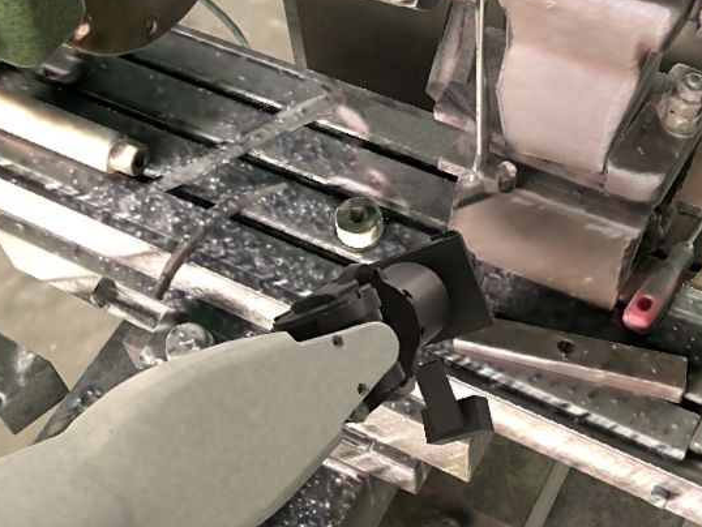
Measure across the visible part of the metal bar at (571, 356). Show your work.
True span ~ 3.3 cm
Endpoints: (567, 375), (576, 335)
Span in the image = sqrt((576 - 567)**2 + (375 - 335)**2) = 41 px
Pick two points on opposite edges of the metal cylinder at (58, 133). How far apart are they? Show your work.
True span ~ 3.8 cm
Endpoints: (52, 149), (67, 112)
Span in the image = sqrt((67 - 52)**2 + (149 - 112)**2) = 40 px
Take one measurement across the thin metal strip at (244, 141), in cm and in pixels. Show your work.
True span ~ 19.3 cm
Endpoints: (150, 186), (331, 100)
Span in the image = sqrt((331 - 150)**2 + (186 - 100)**2) = 200 px
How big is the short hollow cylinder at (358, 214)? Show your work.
True span ~ 4.4 cm
Endpoints: (358, 196), (358, 246)
Span in the image = 246 - 196 = 50 px
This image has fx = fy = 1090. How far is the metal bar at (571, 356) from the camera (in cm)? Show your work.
Distance = focal length * true span / span in the image = 1090 * 3.3 / 41 = 87.7 cm
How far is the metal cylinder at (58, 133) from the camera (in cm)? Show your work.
Distance = focal length * true span / span in the image = 1090 * 3.8 / 40 = 103.5 cm
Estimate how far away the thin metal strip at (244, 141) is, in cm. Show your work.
Distance = focal length * true span / span in the image = 1090 * 19.3 / 200 = 105.2 cm
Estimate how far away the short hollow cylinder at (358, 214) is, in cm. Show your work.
Distance = focal length * true span / span in the image = 1090 * 4.4 / 50 = 95.9 cm
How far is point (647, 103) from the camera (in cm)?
81.4
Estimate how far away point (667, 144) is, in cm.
78.9
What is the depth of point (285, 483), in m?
0.566
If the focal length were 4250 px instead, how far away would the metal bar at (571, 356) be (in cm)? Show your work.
Distance = focal length * true span / span in the image = 4250 * 3.3 / 41 = 342.1 cm
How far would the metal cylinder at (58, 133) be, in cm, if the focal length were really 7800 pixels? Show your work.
Distance = focal length * true span / span in the image = 7800 * 3.8 / 40 = 741.0 cm
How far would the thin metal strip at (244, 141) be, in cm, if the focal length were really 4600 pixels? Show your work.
Distance = focal length * true span / span in the image = 4600 * 19.3 / 200 = 443.9 cm
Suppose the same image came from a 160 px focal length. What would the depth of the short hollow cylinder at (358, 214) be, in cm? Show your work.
Distance = focal length * true span / span in the image = 160 * 4.4 / 50 = 14.1 cm
